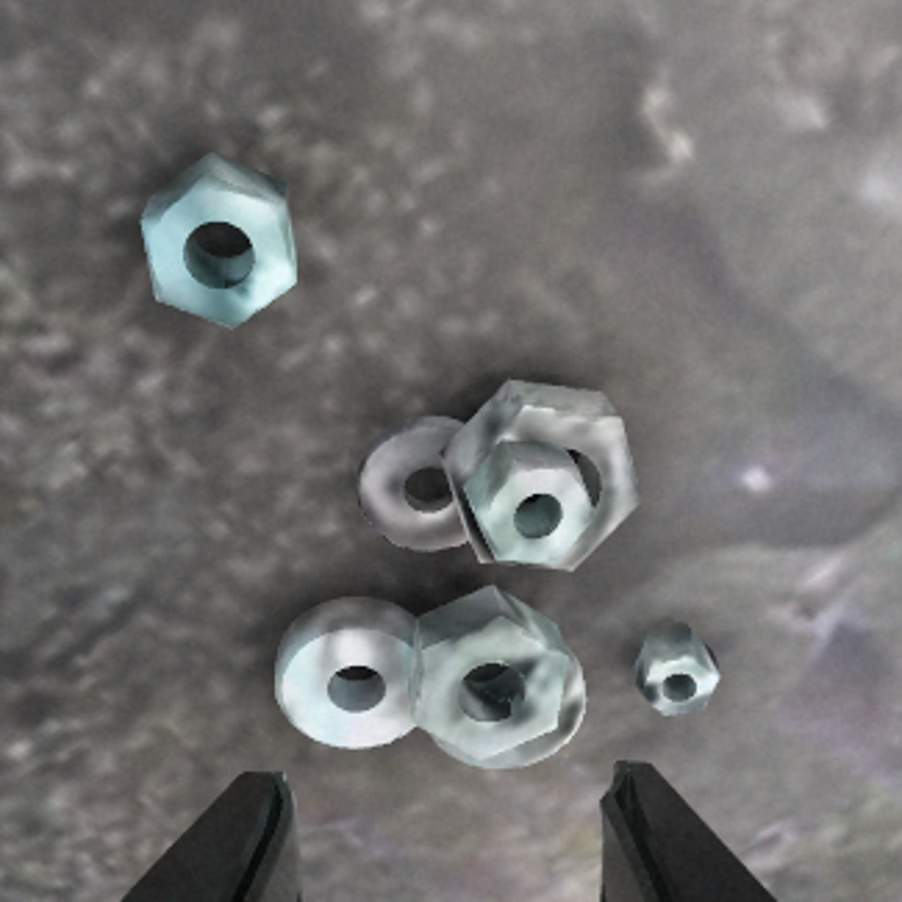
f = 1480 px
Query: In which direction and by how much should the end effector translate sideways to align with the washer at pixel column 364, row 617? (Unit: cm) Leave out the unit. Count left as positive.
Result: +1.2
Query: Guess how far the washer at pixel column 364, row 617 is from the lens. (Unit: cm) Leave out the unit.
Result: 19.5
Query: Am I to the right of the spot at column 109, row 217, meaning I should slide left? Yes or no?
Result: yes
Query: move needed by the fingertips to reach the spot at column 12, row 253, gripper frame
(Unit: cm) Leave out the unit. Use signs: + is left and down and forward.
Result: (+5.3, -4.0, +5.6)
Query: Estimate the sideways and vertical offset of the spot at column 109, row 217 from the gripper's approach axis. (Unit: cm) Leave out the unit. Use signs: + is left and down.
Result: (+4.1, -4.5)
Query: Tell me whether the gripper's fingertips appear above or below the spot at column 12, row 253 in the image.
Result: below
